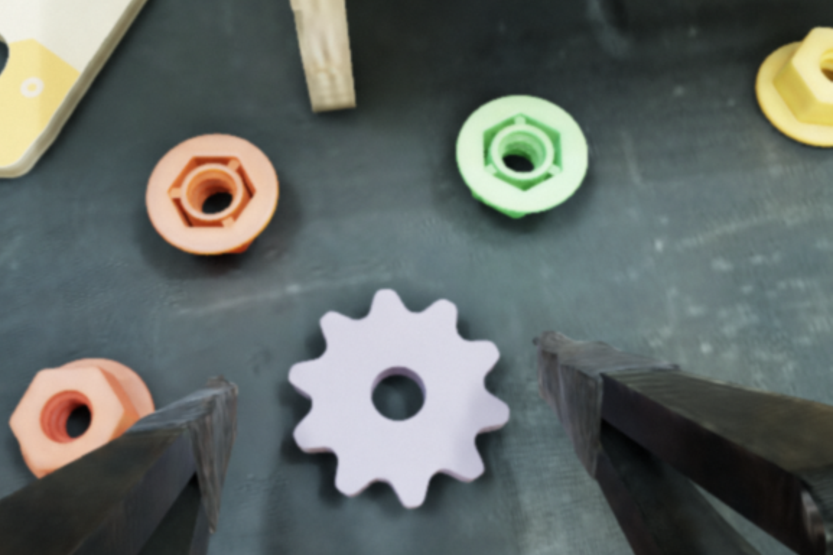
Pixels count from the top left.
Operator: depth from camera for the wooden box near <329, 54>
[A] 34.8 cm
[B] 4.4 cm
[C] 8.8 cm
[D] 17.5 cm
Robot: [D] 17.5 cm
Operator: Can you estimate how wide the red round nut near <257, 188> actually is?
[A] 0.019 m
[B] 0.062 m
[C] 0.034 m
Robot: [C] 0.034 m
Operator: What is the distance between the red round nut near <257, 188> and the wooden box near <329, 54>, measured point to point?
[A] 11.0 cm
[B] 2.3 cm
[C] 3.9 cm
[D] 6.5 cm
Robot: [C] 3.9 cm
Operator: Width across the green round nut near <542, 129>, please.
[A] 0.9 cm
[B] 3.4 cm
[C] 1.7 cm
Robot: [B] 3.4 cm
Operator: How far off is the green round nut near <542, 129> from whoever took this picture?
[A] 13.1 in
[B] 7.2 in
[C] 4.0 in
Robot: [B] 7.2 in
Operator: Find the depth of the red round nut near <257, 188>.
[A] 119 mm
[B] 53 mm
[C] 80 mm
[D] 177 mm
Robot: [D] 177 mm
